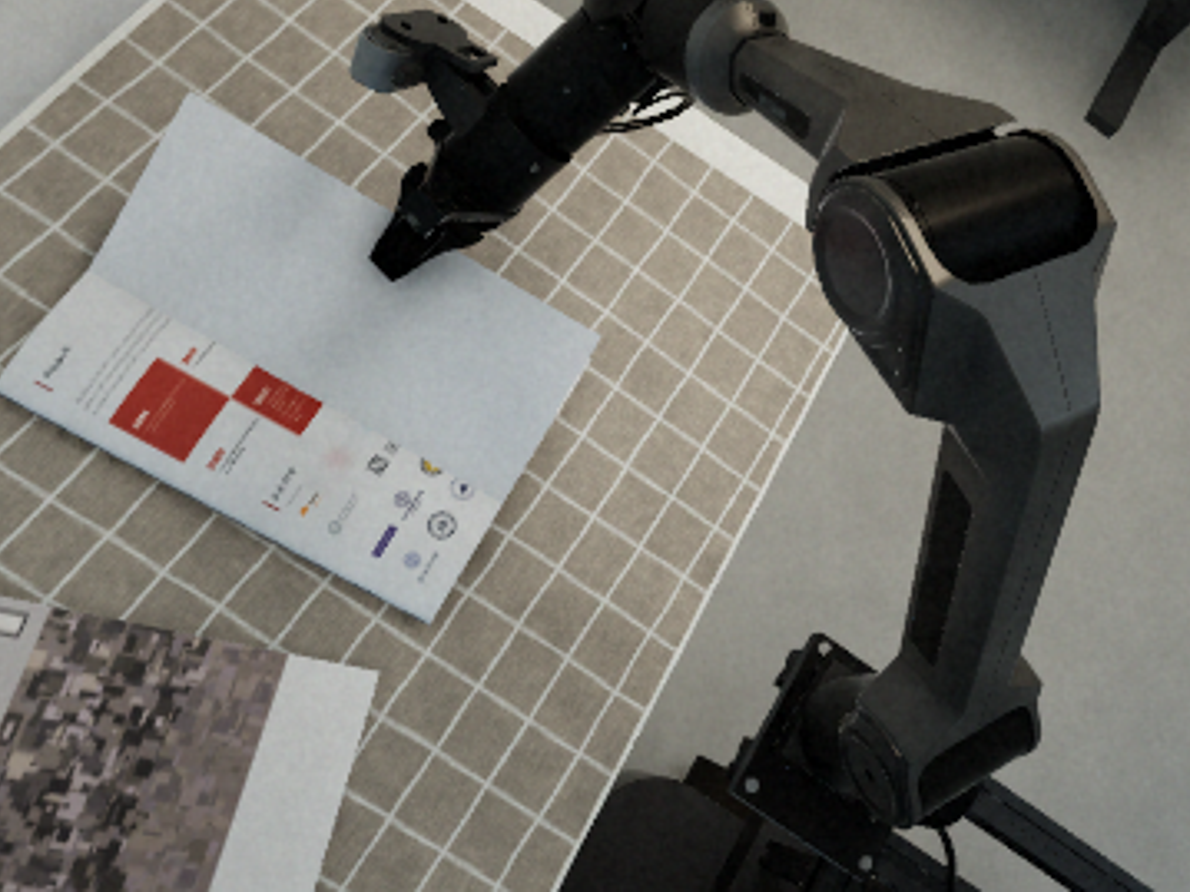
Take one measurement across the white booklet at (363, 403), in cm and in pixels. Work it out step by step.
Actual size ≈ 29.0 cm
Edges: (103, 248), (509, 490)
Size in pixels = √((509 - 103)² + (490 - 248)²) = 473 px
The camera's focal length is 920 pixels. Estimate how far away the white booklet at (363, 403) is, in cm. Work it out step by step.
Depth = focal length × actual size / size in pixels = 920 × 29.0 / 473 = 56.4 cm
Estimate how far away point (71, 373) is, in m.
0.556
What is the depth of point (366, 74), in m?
0.487
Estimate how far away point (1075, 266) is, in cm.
33.5
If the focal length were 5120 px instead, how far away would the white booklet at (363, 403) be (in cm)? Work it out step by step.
Depth = focal length × actual size / size in pixels = 5120 × 29.0 / 473 = 313.9 cm
